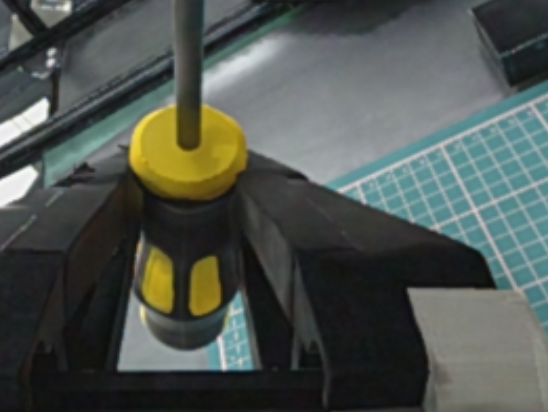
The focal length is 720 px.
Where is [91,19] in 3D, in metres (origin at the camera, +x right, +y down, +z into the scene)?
(-0.184, -0.187, 0.699)

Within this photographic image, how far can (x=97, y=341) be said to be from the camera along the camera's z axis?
0.418ft

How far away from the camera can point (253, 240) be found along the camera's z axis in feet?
0.42

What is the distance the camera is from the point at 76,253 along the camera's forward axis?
9.7 centimetres

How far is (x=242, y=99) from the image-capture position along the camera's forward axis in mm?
518

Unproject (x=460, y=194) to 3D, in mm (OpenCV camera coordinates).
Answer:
(95, -7, 386)

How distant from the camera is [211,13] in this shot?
612 millimetres

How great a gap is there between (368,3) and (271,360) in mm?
430

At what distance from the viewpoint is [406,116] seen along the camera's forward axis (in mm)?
438

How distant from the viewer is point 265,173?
5.37 inches

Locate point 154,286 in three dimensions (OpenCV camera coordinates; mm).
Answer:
(-29, 19, 169)

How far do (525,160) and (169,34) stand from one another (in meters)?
0.35

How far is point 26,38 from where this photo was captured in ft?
2.29

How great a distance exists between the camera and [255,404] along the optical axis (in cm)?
9.1
